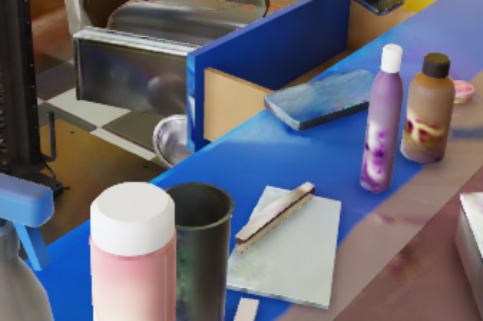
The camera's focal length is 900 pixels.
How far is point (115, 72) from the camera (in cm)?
170.5
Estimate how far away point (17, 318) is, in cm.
57.7
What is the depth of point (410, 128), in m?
0.963
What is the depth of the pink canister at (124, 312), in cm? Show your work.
Real size ≈ 5.0 cm
Edges: (93, 312), (174, 312)
Size in the image = 174 - 93 = 81 px
Distance = focal length × real size / size in the image = 900 × 5.0 / 81 = 55.6 cm
